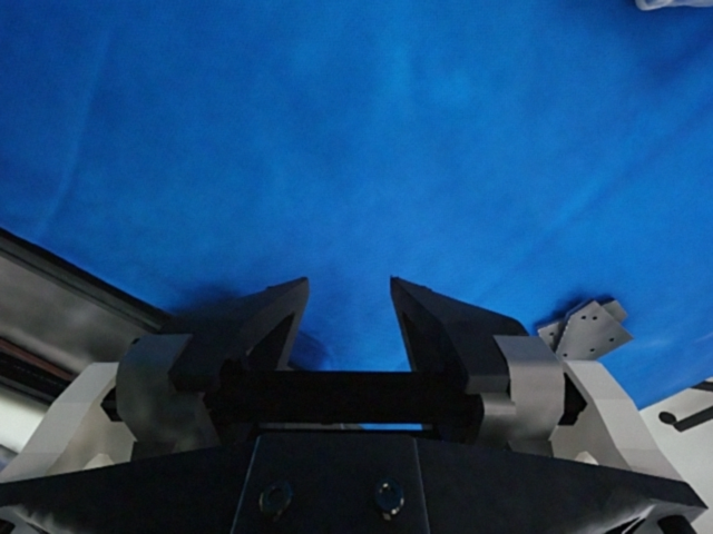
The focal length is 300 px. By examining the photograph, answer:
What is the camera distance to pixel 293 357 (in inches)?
10.36

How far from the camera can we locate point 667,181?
7.74 inches

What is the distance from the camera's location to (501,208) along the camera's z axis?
0.209 metres

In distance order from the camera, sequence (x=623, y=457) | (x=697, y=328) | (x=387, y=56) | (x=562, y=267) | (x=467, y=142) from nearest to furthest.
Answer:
(x=623, y=457)
(x=387, y=56)
(x=467, y=142)
(x=562, y=267)
(x=697, y=328)

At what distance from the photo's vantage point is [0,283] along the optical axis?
10.12 inches

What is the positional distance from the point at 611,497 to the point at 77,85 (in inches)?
11.45

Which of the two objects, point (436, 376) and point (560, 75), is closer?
point (436, 376)

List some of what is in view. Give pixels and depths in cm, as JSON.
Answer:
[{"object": "plate", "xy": [587, 339], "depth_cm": 24.7}]

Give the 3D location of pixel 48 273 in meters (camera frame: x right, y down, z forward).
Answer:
(-0.233, 0.005, 0.227)

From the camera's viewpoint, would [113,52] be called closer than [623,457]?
No

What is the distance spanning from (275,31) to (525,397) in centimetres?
20.4

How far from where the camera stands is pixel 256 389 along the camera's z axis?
82mm

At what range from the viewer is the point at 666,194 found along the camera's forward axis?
0.658 ft

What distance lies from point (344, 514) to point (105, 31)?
0.249 m

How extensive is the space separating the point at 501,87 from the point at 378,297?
164 mm

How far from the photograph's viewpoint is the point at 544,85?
0.567 feet

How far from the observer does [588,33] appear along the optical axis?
0.161 meters

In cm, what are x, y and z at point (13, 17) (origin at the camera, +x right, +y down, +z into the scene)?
(-18.8, -13.7, 16.5)
